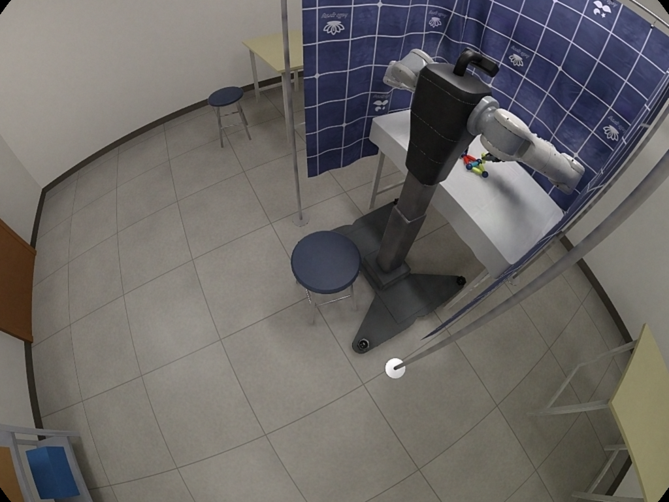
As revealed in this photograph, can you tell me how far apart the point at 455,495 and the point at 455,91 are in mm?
1880

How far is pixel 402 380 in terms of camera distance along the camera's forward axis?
1418 millimetres

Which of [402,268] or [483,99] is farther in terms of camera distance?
[402,268]

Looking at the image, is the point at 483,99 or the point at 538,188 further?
the point at 538,188

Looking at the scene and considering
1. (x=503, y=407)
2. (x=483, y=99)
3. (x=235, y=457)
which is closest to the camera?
(x=483, y=99)

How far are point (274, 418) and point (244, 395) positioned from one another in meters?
0.206

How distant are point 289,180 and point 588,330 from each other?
2701 millimetres

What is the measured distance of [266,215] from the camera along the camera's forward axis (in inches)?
76.53

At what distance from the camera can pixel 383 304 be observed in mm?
1590

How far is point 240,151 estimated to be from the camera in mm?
2288

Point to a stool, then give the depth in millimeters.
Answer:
(318,264), 1242 millimeters

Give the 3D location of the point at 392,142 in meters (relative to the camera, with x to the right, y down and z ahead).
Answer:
(0.291, -0.541, 1.313)

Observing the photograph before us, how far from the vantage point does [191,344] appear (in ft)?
4.807

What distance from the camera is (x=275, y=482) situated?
1.106m

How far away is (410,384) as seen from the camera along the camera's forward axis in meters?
1.409

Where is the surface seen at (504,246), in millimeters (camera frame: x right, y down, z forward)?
(689, -20, 1001)

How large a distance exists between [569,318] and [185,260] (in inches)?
112.12

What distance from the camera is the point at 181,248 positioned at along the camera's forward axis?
1785 millimetres
